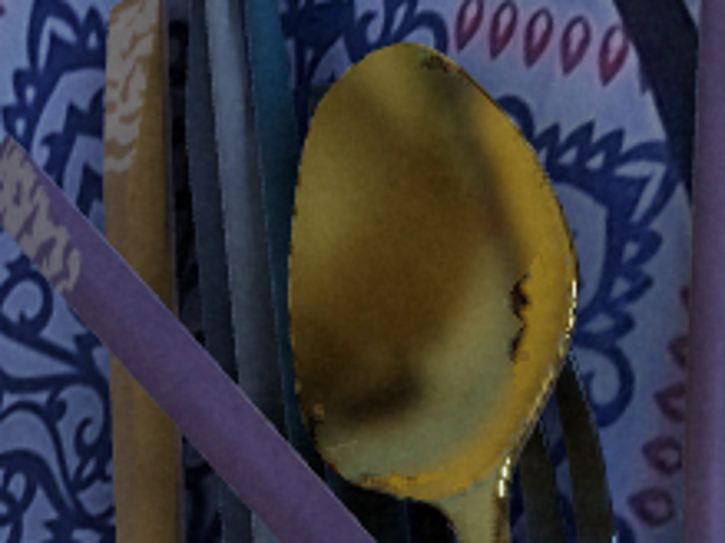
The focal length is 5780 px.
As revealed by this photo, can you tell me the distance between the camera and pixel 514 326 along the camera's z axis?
56.4cm

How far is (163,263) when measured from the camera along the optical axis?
61.6 centimetres

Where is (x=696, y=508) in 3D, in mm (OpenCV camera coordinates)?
(32, 22, 547)

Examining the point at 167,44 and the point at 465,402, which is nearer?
the point at 465,402

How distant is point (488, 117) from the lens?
0.564 metres

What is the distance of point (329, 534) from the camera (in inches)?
21.64

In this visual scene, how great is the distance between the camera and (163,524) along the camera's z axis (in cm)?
60.4

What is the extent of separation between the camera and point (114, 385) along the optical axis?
612mm

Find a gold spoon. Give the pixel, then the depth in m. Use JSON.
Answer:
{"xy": [395, 309], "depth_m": 0.574}

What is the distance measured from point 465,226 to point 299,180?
0.019m

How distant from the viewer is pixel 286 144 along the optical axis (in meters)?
0.599

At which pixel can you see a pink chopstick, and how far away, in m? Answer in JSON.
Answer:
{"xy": [177, 352], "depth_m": 0.569}

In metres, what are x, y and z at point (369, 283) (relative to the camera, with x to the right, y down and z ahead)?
(0.001, 0.001, 0.576)

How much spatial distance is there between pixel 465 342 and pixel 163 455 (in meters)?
0.050

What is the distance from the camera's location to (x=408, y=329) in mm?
573

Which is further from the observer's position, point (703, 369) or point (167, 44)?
point (167, 44)

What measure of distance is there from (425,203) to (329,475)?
2.9cm

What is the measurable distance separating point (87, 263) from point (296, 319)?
0.072 ft
